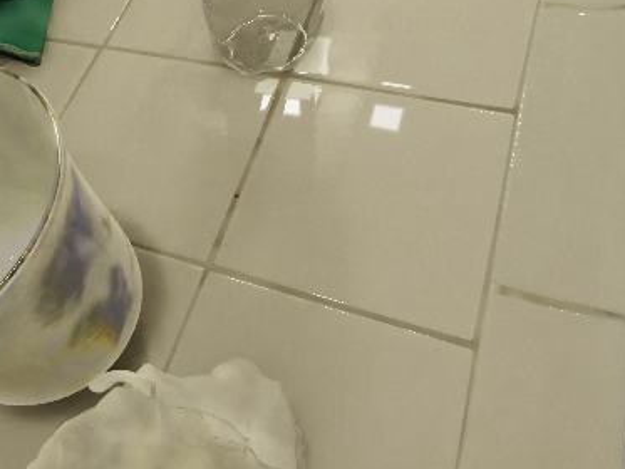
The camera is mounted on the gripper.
From the viewpoint of this photo, point [12, 345] is 4.3 in away.
Point [153, 379] appears at a camera distance of 4.2 in.
The distance between the lens and point [461, 51] is 10.2 in.
Relative to the camera, point [604, 213] sits at a depth of 8.6 in.
